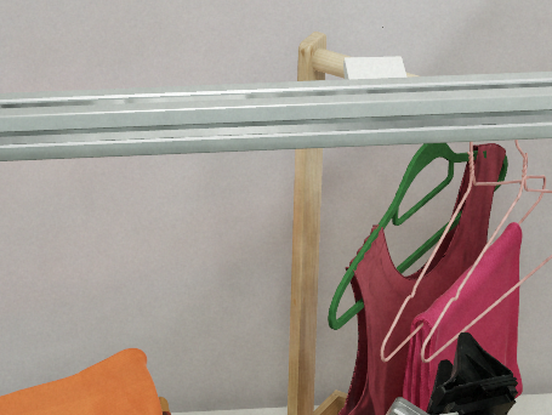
[request] Work out how far the green hanger located at column 430, row 152 is from the camera's viewpoint. Report lengths in m.
[reply] Its depth is about 3.31 m.
[request] Checking: how far is the spot at column 400, row 112 from my camera right now (m)?
[reply] I'd estimate 2.34 m.
[request] Would you say the spot at column 448, row 129 lies more than 1 m from where the camera is?
[reply] Yep.
